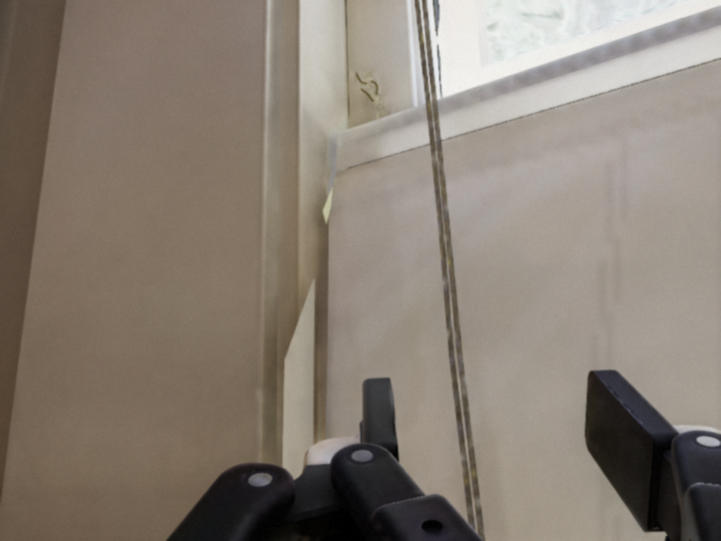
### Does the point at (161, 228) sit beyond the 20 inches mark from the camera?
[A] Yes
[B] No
[B] No

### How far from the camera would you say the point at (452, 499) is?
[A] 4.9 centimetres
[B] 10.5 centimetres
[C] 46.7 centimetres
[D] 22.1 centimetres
[D] 22.1 centimetres

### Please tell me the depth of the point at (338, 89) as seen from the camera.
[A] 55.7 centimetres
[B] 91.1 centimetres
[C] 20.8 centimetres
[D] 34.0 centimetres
[D] 34.0 centimetres

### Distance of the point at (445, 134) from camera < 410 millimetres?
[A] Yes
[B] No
[A] Yes

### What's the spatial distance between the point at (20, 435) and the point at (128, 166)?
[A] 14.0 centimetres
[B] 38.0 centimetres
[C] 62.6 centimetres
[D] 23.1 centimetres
[A] 14.0 centimetres

